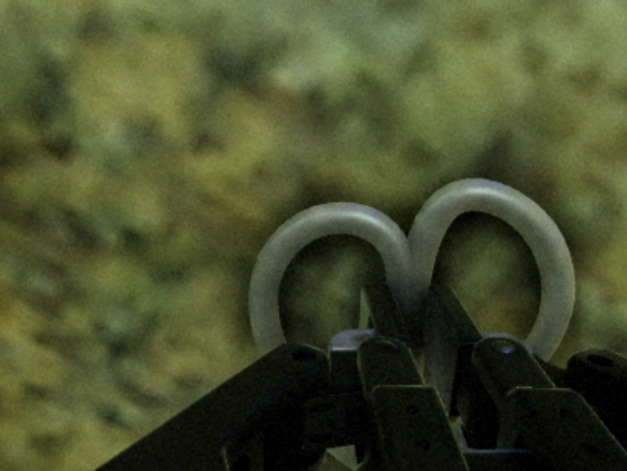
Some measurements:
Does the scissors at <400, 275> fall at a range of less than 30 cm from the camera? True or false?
true
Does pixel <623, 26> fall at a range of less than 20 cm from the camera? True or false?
true
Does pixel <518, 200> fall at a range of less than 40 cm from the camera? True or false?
true
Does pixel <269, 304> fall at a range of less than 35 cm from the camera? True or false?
true
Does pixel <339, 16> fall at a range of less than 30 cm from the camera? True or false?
true
